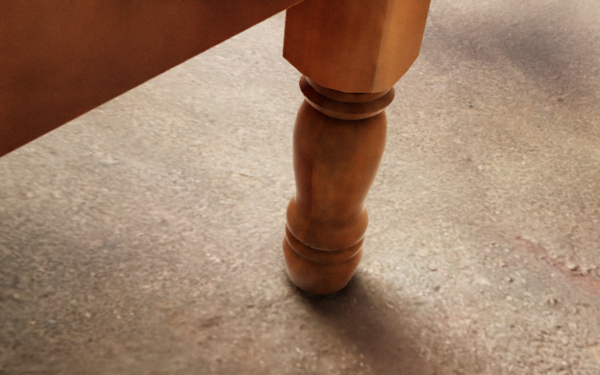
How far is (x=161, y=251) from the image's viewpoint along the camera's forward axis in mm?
591

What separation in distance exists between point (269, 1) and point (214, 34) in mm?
40

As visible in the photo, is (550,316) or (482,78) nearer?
(550,316)

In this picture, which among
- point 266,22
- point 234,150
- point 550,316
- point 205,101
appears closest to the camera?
point 550,316

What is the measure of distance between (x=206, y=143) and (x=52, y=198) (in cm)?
16.3

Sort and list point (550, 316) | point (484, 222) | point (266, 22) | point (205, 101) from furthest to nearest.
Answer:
point (266, 22), point (205, 101), point (484, 222), point (550, 316)

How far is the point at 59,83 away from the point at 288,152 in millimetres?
472

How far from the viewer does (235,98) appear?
2.572 ft

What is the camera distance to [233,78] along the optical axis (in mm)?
817

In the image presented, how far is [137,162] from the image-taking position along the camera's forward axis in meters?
0.681

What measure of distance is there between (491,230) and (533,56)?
14.74 inches

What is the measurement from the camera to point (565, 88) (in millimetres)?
869

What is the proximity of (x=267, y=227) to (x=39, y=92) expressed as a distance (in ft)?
1.293

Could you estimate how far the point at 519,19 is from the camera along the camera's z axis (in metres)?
1.013

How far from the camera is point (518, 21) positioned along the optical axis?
39.70 inches

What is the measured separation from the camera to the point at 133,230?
0.608 meters

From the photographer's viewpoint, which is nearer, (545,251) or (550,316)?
(550,316)

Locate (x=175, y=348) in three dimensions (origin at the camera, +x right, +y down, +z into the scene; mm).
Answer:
(-92, 119, 517)

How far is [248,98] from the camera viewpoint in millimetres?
788

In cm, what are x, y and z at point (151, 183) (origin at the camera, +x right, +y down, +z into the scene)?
(-14.0, -0.3, 65.8)

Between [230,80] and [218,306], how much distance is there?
341mm

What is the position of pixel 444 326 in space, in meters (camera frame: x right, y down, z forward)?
(0.115, 0.111, 0.556)
